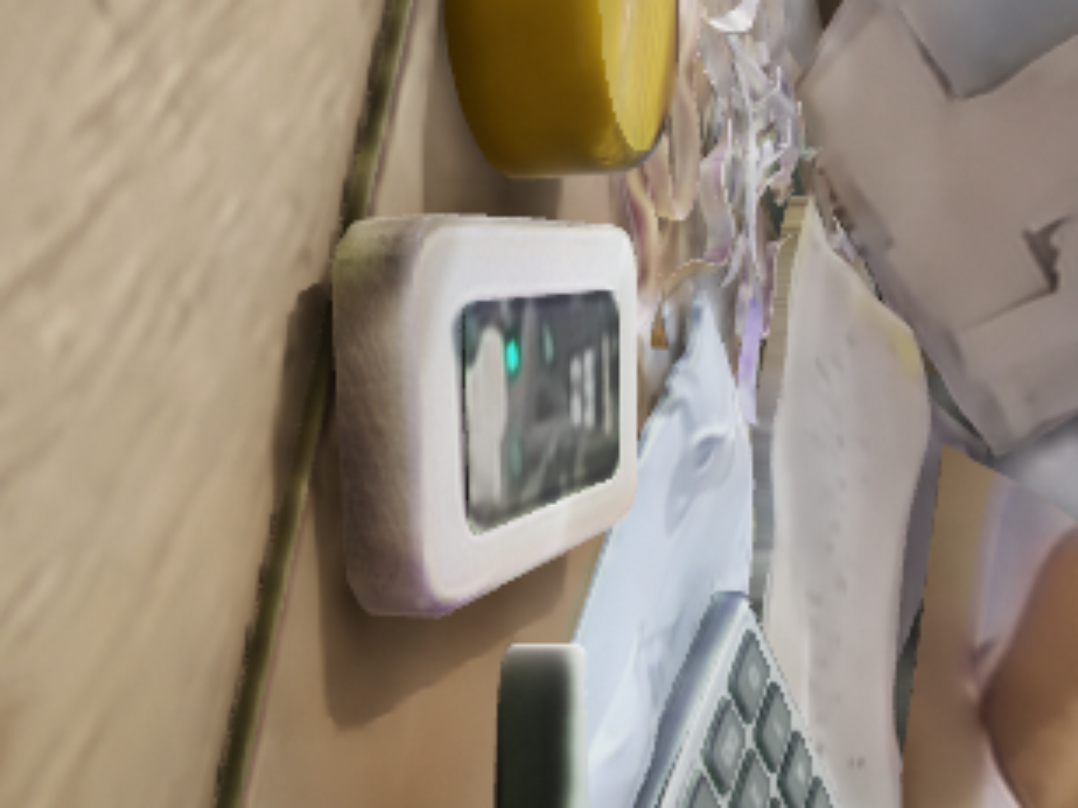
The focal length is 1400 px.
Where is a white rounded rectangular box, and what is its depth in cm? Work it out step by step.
Position in the image: (463, 501)
Endpoints: (484, 216), (484, 593)
Apparent size = 593 − 216 = 377 px
True size ≈ 6.1 cm
Distance = focal length × true size / apparent size = 1400 × 6.1 / 377 = 22.7 cm
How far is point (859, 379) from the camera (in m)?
0.51
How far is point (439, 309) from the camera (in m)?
0.21
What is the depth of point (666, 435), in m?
0.34
